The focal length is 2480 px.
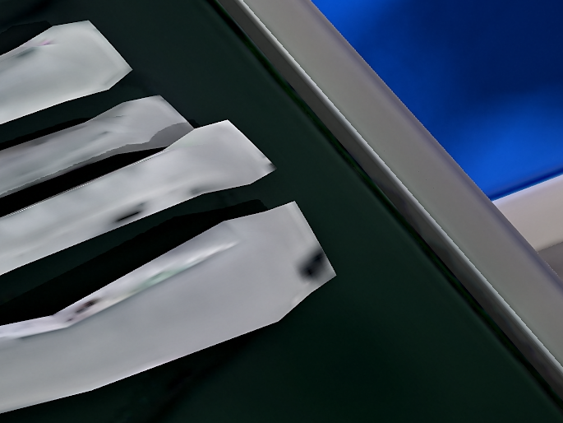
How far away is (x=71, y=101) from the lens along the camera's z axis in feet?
2.084

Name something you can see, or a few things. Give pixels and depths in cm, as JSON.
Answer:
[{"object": "long white strip", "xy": [82, 49], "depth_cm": 63.3}]

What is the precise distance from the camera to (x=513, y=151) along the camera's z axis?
3.530ft

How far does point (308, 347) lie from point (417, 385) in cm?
2.7

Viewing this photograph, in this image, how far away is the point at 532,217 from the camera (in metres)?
1.128

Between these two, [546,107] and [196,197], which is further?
[546,107]

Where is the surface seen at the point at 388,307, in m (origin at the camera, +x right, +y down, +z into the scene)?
(0.025, 0.023, 0.592)

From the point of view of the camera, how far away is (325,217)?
0.612m

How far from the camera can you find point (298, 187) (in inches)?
24.36

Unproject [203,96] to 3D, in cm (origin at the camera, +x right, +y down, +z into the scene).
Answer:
(-2.0, -3.0, 64.0)

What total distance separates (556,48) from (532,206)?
10.3 cm

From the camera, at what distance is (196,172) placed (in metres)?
0.602

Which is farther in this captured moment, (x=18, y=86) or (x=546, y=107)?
(x=546, y=107)

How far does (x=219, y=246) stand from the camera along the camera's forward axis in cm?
58.5

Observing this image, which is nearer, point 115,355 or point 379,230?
point 115,355

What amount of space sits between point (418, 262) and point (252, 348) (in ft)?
0.164

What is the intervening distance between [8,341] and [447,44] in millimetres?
471

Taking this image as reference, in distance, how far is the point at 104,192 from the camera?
0.594m
